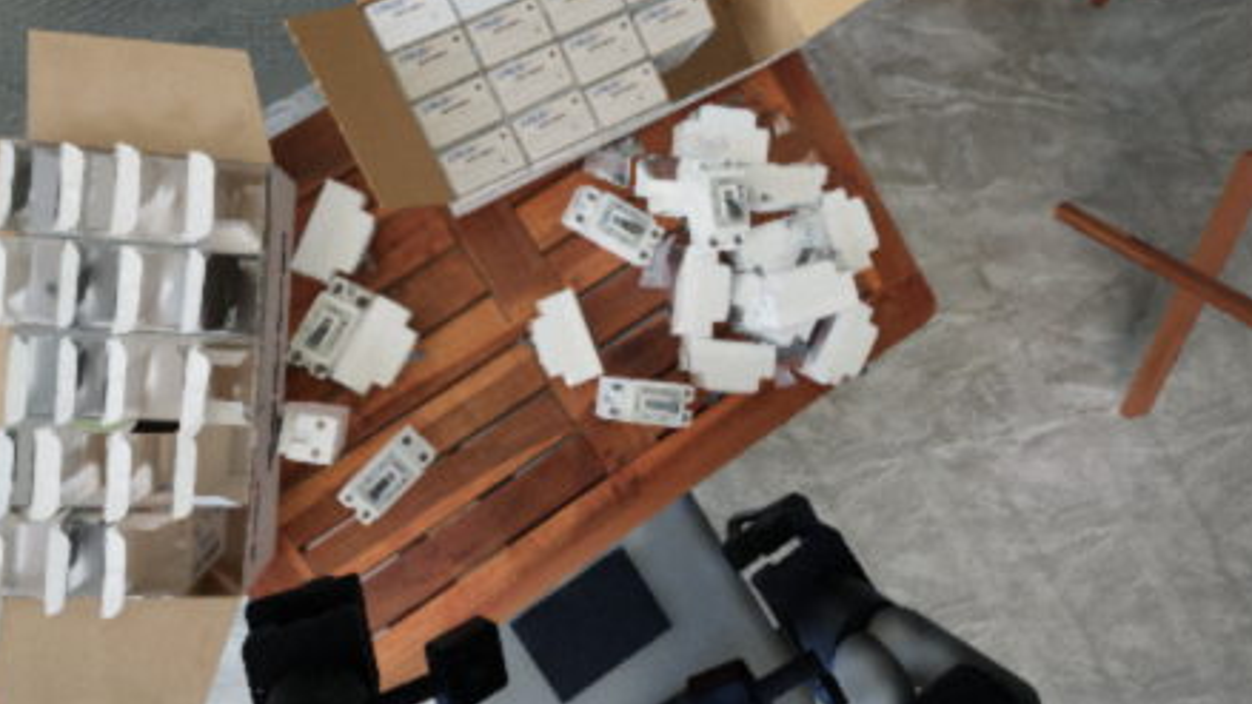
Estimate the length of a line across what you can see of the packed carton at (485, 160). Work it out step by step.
Real size ≈ 6.2 cm
Edge pixels: (445, 179), (518, 145)
Size in pixels = √((518 − 445)² + (179 − 145)²) = 81 px
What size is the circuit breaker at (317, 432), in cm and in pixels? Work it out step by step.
Real size ≈ 5.4 cm
Edge pixels: (274, 425), (344, 437)
Size in pixels = √((344 − 274)² + (437 − 425)²) = 71 px
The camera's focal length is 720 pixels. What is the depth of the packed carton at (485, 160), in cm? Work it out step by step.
Distance = focal length × real size / size in pixels = 720 × 6.2 / 81 = 55.1 cm
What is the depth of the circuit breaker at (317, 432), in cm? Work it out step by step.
Distance = focal length × real size / size in pixels = 720 × 5.4 / 71 = 54.8 cm
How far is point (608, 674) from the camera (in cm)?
107.4
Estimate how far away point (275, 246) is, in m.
0.543
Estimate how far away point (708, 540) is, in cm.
110.0
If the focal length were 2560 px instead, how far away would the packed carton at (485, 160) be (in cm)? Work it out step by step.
Distance = focal length × real size / size in pixels = 2560 × 6.2 / 81 = 196.0 cm
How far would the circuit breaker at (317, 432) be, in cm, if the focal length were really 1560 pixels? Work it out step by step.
Distance = focal length × real size / size in pixels = 1560 × 5.4 / 71 = 118.6 cm
